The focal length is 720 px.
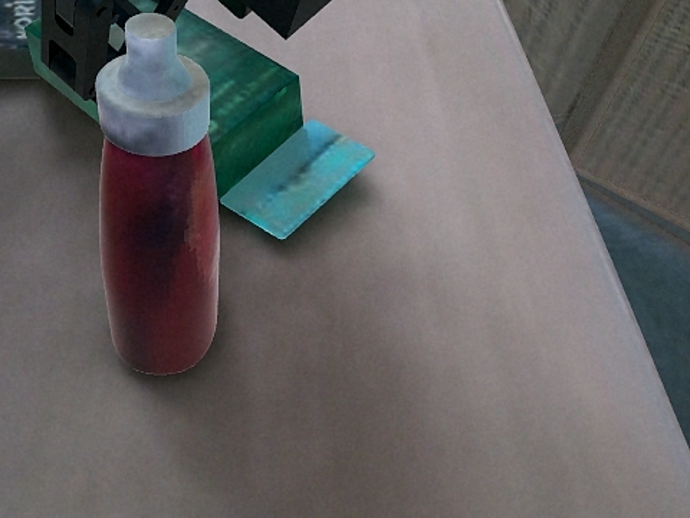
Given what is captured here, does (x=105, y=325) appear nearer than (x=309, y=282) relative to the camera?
Yes

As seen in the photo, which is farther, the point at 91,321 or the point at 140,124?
the point at 91,321

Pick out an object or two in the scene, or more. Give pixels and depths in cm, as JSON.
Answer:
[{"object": "red ketchup bottle", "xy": [147, 311], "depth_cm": 29.0}]

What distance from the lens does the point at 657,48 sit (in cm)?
135.2

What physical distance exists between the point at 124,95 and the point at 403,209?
216 mm

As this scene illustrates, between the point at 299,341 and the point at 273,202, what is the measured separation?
89mm

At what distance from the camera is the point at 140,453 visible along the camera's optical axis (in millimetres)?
306

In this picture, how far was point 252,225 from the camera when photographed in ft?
1.326

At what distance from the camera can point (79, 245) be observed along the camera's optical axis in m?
0.376

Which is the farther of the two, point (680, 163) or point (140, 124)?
point (680, 163)

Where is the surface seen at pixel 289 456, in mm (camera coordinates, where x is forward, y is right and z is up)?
(316, -24, -87)

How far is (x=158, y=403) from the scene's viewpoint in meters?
0.323

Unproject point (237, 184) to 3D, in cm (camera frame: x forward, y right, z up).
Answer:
(41.4, -6.2, 4.3)

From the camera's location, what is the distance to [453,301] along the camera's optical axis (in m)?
0.390

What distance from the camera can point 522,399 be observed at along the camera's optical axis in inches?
14.01

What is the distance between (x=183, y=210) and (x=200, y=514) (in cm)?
12.5

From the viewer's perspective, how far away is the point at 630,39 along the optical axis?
1.380 metres

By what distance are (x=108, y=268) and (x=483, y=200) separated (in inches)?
9.65
